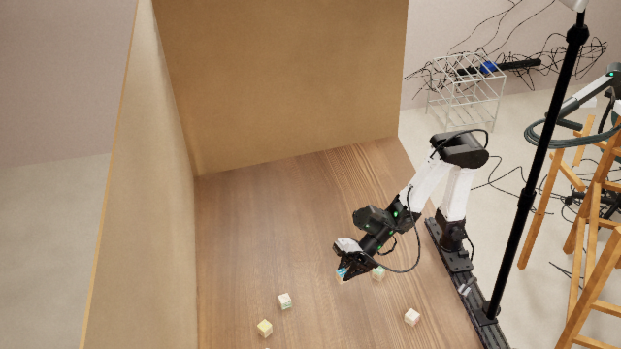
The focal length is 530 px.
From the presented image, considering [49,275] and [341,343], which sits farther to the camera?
[49,275]

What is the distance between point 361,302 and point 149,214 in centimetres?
71.5

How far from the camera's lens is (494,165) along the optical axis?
122.28 inches

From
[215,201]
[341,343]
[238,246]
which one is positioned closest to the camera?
[341,343]

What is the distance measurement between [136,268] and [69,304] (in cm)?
181.7

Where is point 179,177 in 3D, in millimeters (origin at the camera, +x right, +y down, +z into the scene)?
(-387, 10, 1562)

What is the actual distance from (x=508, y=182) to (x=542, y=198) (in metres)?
0.76

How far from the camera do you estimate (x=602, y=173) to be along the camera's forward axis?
7.354ft

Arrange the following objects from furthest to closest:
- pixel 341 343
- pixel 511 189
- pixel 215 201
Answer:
pixel 511 189 > pixel 215 201 > pixel 341 343

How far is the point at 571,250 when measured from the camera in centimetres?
256.5

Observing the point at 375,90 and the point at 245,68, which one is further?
the point at 375,90

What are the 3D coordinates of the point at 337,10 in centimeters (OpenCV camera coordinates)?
(8.7, -53.5, 172.9)

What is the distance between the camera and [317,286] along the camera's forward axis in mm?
1564

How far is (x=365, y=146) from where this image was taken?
81.37 inches

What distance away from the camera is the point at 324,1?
169.8 centimetres

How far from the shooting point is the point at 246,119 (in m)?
1.88

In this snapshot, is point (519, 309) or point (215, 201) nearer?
point (215, 201)

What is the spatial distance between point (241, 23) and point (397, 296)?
955mm

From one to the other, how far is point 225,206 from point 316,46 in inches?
24.78

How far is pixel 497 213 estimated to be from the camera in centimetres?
280.5

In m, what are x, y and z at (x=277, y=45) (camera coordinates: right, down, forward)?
(-0.110, -0.424, 1.740)

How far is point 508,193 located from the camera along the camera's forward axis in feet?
9.56

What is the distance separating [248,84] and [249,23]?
213 millimetres
